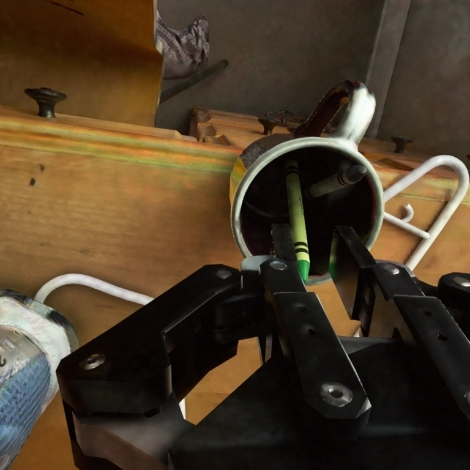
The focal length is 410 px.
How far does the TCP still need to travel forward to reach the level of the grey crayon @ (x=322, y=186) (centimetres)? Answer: It's 6.9 cm.
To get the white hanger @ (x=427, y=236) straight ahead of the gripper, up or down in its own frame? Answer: To aim directly at the white hanger @ (x=427, y=236), the end effector must shift, in its own frame, down.
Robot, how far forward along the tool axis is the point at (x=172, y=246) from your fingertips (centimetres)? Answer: Roughly 10.7 cm.
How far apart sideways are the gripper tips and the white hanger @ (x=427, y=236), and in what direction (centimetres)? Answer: Roughly 10.9 cm to the right for the white hanger @ (x=427, y=236).
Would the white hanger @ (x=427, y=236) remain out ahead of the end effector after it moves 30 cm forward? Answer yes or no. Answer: No
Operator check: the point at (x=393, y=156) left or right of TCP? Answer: From what I can see, right.
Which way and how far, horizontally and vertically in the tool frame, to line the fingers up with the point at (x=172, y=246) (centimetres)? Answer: In the end effector's frame, pointing the fingers straight at the point at (x=172, y=246) calls for a shift of 7.3 cm to the left and 4.8 cm down.
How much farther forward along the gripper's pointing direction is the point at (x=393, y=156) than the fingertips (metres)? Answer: Close to 0.343 m.
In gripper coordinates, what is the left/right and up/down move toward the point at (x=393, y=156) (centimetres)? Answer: The sideways and vertical offset from the gripper's axis to the point at (x=393, y=156) is 16.4 cm to the right and 3.6 cm down.
